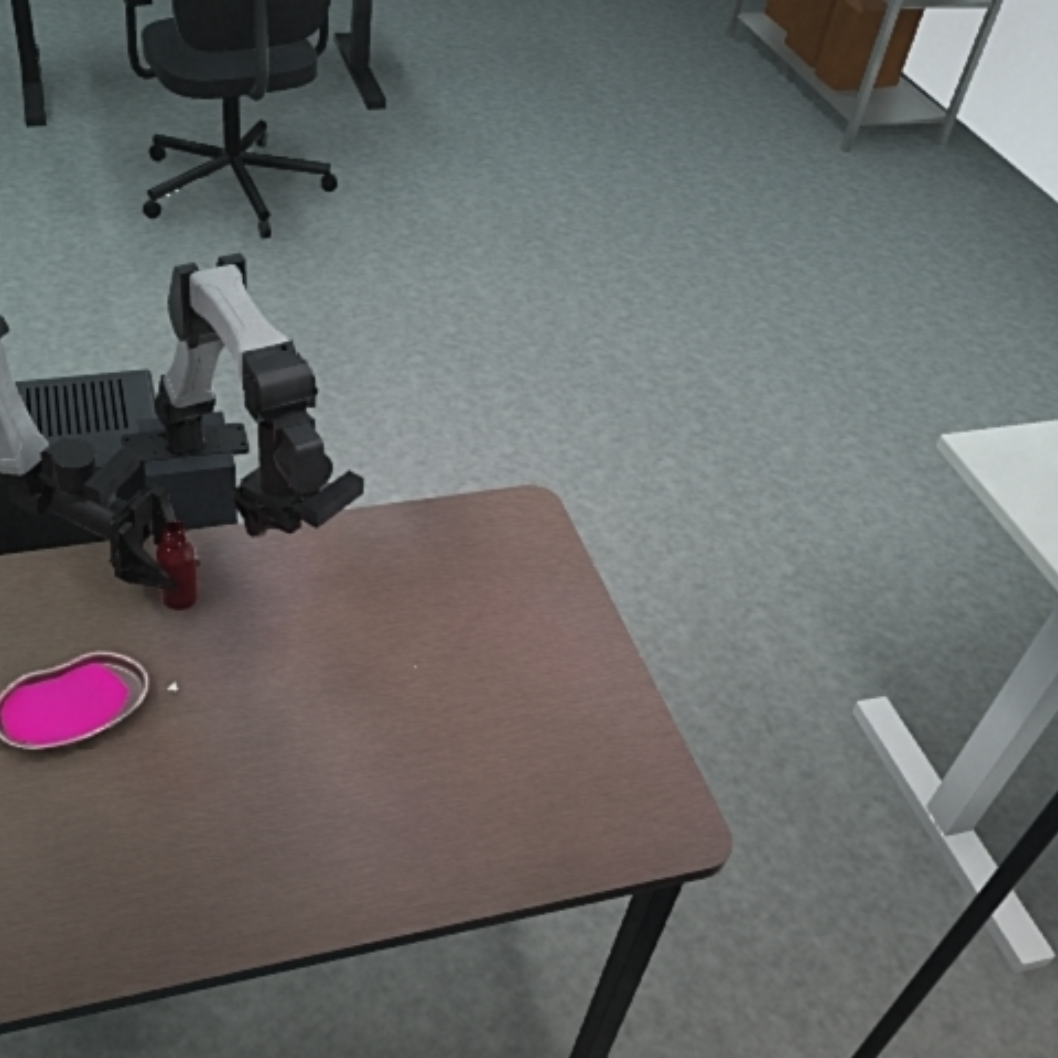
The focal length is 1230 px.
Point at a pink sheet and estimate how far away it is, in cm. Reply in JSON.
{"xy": [87, 691], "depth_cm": 161.2}
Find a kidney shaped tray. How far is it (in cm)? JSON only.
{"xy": [113, 660], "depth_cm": 164.2}
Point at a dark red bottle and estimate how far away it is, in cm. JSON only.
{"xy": [186, 571], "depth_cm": 167.6}
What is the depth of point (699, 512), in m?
3.054
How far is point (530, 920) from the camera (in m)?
2.235
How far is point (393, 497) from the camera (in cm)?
301.5
